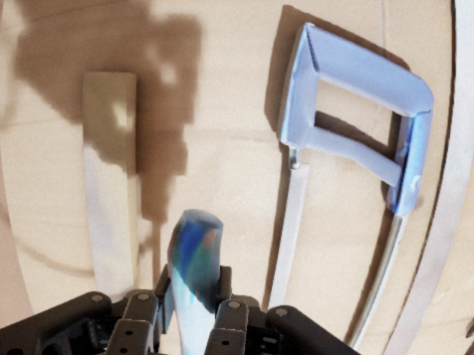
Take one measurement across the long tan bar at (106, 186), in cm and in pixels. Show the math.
True size ≈ 3.7 cm
Edge pixels: (85, 187), (136, 186)
Size in pixels = √((136 - 85)² + (187 - 186)²) = 51 px
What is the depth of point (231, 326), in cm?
10.1
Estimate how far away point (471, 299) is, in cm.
24.5
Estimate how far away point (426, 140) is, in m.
0.184
